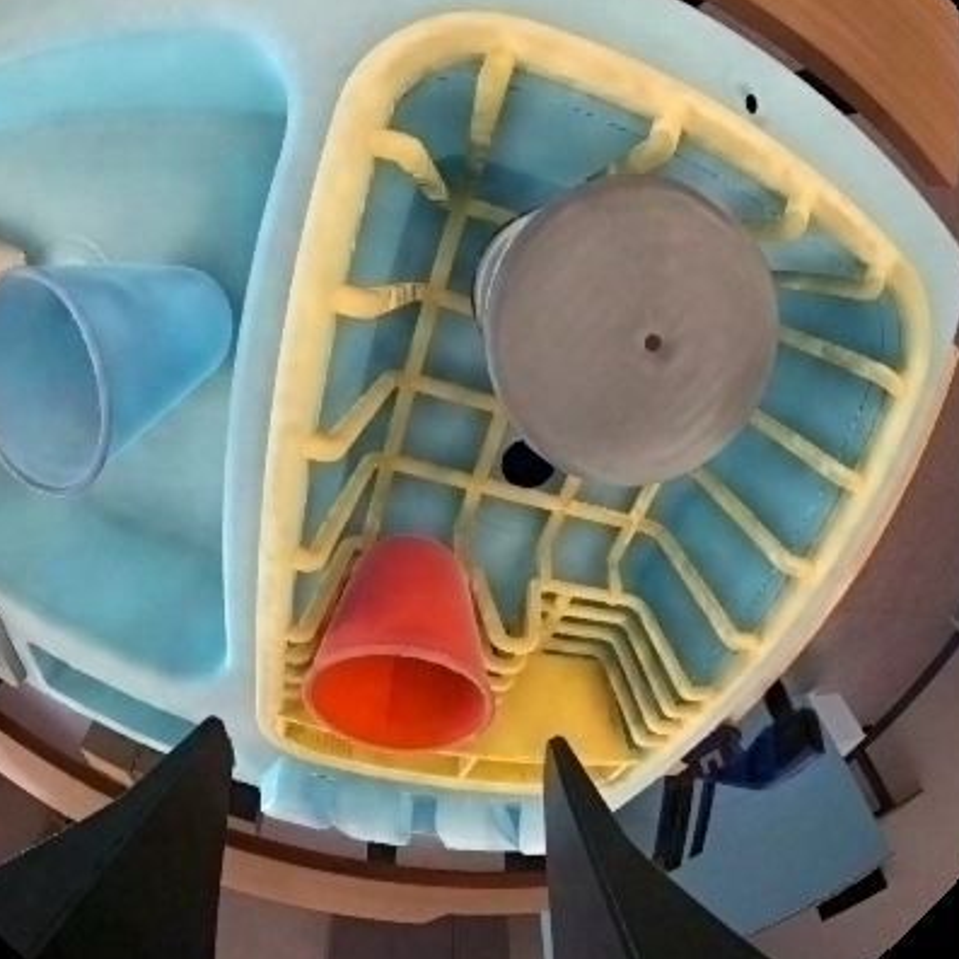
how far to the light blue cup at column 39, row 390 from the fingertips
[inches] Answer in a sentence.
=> Right now, the light blue cup at column 39, row 390 is 4.6 inches from the gripper tips.
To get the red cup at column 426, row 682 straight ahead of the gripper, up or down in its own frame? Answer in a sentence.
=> In the gripper's own frame, the vertical direction toward the red cup at column 426, row 682 is down.
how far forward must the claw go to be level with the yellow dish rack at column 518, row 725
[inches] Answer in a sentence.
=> The forward distance from the fingertips along the gripper's axis to the yellow dish rack at column 518, row 725 is 1.9 inches.
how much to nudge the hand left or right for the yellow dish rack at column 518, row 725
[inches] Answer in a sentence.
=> Lining my fingers up with the yellow dish rack at column 518, row 725 takes a sideways move of 1.3 inches right.
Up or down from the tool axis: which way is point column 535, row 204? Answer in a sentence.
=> In the end effector's frame, pointing straight at point column 535, row 204 requires the gripper to move up.
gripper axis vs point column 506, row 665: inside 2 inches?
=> Yep.
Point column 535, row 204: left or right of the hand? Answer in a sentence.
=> To center on point column 535, row 204, the arm must translate right.
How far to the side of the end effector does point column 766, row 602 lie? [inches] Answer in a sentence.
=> Laterally, point column 766, row 602 lies away from the gripper tips by 3.9 inches right.
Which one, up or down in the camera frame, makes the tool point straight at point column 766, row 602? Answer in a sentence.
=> Seen from the hand camera, aiming at point column 766, row 602 calls for a shift up.
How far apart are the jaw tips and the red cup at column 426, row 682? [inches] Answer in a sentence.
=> Measured from the fingertips, the red cup at column 426, row 682 is 1.7 inches away.
